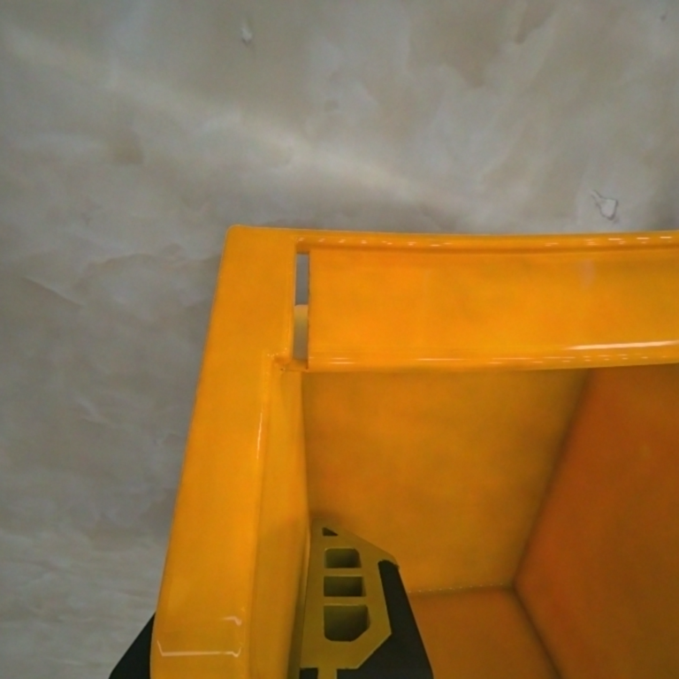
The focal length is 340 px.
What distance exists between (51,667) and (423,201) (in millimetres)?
453

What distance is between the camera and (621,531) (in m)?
0.105

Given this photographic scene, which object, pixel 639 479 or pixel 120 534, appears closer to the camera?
pixel 639 479

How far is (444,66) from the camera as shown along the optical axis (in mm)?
118

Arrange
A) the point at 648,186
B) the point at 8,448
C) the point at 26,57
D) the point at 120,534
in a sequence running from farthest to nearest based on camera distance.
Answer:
the point at 120,534, the point at 8,448, the point at 648,186, the point at 26,57

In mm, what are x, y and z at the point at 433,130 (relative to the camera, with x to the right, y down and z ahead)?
(35, -78, 127)

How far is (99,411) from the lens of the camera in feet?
0.568

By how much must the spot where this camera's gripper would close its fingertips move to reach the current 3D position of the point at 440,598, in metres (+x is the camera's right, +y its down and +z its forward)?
(0.060, 0.051, 0.029)

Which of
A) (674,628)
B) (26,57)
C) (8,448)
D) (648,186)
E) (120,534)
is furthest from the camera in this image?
(120,534)

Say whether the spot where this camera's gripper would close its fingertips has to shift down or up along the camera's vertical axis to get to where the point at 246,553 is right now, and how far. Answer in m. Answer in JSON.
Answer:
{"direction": "up", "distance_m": 0.045}

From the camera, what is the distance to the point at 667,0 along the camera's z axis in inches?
4.49

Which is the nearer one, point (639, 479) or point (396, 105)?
point (639, 479)

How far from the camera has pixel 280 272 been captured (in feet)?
0.199

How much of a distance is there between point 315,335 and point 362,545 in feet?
0.267

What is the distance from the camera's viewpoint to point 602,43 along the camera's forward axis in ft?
0.388

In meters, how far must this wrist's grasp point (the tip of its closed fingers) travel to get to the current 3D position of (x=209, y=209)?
0.128

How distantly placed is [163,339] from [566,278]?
156 mm

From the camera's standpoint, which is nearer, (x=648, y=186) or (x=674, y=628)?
(x=674, y=628)

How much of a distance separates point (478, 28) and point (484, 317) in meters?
0.115

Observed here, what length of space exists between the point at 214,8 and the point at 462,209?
0.359 feet

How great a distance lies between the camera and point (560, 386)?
0.118 m

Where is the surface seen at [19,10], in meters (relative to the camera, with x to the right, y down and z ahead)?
(-0.100, -0.103, 0.106)

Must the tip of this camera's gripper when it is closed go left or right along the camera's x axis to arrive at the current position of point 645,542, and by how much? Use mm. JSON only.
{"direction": "right", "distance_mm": 101}

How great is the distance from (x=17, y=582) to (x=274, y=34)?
0.351 m

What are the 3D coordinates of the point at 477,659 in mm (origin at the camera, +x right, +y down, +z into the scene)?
(57, 131, 139)

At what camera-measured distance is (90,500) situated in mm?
200

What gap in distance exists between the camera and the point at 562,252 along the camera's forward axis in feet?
0.236
